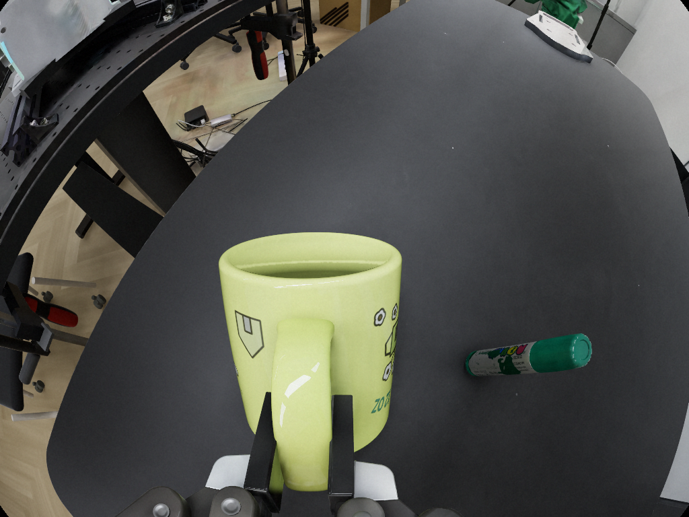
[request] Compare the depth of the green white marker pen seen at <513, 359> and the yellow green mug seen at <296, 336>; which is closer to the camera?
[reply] The yellow green mug.
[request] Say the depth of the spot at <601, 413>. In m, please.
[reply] Roughly 0.175 meters.
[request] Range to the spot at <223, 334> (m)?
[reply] Roughly 0.209 meters.
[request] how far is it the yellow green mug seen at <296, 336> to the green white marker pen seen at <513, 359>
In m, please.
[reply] Roughly 0.120 meters.
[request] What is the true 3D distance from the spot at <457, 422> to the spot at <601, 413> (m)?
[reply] Roughly 0.166 meters.
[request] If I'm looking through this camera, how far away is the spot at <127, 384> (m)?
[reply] Roughly 0.190 meters.
